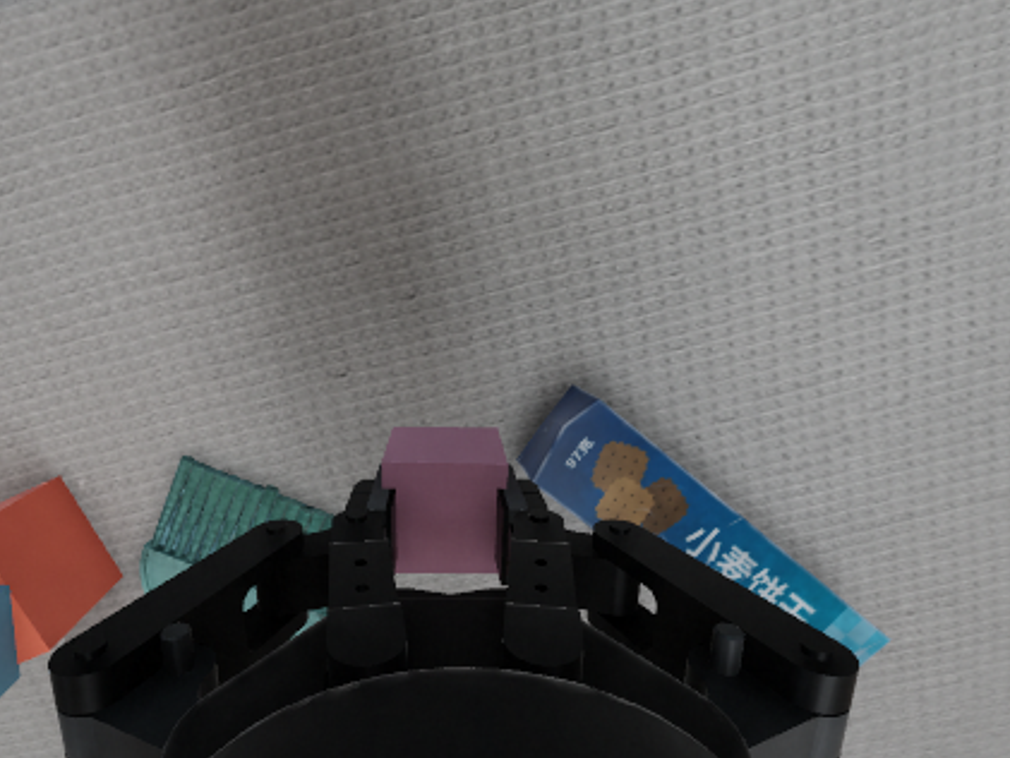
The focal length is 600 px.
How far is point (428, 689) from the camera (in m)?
0.055
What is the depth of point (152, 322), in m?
0.318
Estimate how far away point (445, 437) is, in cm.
18.7
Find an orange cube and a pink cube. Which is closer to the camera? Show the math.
Orange cube: pixel (10, 540), depth ~ 29.1 cm
Pink cube: pixel (442, 473), depth ~ 16.6 cm
Compare the depths: 16.6 < 29.1
Closer: pink cube
